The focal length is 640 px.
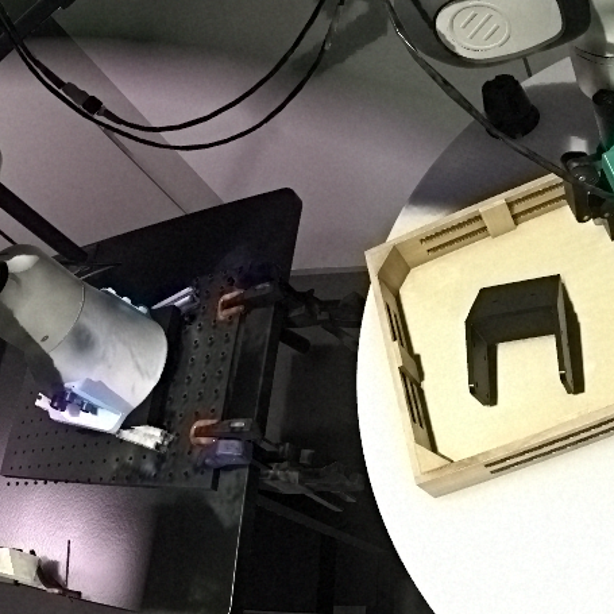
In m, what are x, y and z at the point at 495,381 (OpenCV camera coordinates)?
(0.186, 0.073, 0.610)

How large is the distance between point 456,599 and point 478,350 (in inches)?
9.29

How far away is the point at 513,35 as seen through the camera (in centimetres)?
31.9

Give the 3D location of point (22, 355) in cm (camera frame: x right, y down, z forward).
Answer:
(-51.8, 8.0, 108.4)

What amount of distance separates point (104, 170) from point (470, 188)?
5.116 feet

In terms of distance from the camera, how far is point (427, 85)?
140.0 cm

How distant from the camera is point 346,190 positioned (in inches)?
72.81

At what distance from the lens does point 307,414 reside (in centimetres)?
204.3

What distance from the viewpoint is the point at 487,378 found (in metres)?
0.608

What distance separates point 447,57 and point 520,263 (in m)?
0.364

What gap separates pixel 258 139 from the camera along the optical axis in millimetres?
1744

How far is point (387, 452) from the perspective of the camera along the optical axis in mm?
633

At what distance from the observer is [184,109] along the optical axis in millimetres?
1705

